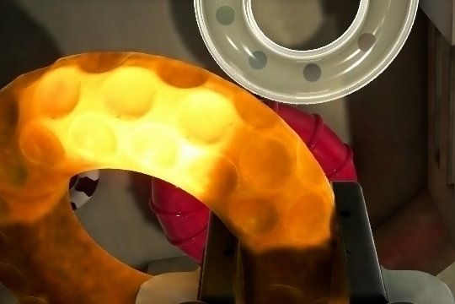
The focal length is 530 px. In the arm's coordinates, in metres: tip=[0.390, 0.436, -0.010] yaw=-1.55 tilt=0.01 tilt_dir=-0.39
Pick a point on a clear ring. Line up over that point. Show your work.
Clear ring: pixel (278, 73)
Going straight down, the gripper lands at: (276, 67)
Error right in the picture ≈ 0.001 m
Error up in the picture ≈ -0.002 m
Picture right, in the arm's axes = (cos(yaw), sin(yaw)) = (cos(-1.55), sin(-1.55)) = (0.021, -1.000)
Picture up, in the arm's axes = (-sin(yaw), cos(yaw)) = (1.000, 0.021)
Move = error right × picture right + error up × picture up = 0.001 × (0.021, -1.000) + (-0.002) × (1.000, 0.021) = (-0.002, -0.001) m
Target = tip + move = (0.390, 0.436) + (-0.002, -0.001) = (0.388, 0.435) m
Distance to move = √((-0.002)² + (-0.001)²) = 0.002 m
Lined up to begin with (within 0.02 m)? 0.002 < 0.02, so yes
